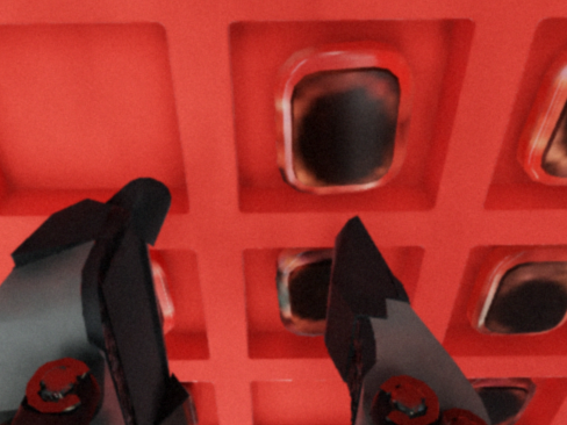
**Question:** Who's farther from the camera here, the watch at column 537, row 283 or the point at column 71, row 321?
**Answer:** I think the watch at column 537, row 283.

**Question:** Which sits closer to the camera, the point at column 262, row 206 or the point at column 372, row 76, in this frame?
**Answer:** I'd say the point at column 372, row 76.

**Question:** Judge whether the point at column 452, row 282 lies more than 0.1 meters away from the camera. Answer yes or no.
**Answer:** Yes

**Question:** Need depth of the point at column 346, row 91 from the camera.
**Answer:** Depth: 0.126 meters.

